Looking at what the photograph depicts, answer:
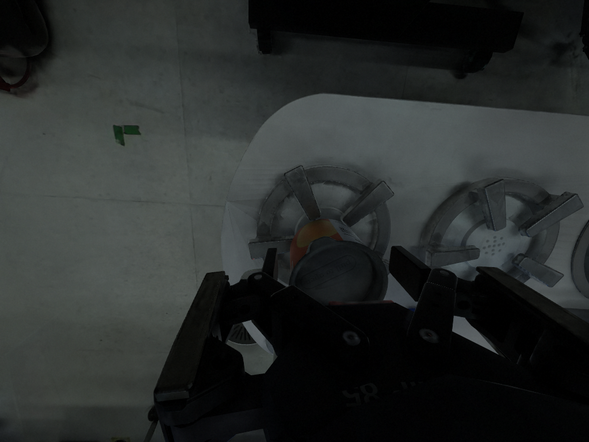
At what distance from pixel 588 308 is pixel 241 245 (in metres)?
0.416

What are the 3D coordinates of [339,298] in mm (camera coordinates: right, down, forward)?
(33, 57, 153)

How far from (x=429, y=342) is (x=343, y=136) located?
166 millimetres

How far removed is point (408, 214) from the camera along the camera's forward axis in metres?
0.209

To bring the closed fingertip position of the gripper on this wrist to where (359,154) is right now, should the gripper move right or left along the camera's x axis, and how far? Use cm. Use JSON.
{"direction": "right", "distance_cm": 3.1}

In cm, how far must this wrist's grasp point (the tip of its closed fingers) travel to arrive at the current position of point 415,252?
11.3

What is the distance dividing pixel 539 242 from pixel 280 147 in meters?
0.278

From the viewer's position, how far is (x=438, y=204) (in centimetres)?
20.7

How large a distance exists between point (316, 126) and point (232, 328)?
16.6cm

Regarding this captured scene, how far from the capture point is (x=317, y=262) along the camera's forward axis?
144mm

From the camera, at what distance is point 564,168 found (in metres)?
0.199

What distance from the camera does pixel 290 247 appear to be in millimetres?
188

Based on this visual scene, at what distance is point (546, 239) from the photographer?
0.207 metres

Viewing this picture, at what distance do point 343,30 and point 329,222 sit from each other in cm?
51.5

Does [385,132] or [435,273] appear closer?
[435,273]

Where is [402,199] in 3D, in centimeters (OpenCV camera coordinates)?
(10.6, -2.1, 20.4)

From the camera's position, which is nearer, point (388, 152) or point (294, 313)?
point (294, 313)

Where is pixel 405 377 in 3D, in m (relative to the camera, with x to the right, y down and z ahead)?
(0.033, 0.046, 0.061)

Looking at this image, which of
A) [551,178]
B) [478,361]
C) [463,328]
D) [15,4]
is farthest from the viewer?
[15,4]

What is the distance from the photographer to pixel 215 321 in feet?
0.270

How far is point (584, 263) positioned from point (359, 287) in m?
0.368

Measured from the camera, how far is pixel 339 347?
64mm

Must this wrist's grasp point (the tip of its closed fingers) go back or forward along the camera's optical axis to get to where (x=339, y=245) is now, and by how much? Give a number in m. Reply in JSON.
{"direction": "back", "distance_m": 0.041}

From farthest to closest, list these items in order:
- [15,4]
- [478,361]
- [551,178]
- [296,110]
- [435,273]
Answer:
[15,4], [551,178], [296,110], [435,273], [478,361]

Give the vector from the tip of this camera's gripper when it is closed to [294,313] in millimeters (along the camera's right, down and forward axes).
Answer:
(-29, 11, -90)

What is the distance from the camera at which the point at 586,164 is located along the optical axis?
19.9 centimetres

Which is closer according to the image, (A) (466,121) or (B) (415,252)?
(A) (466,121)
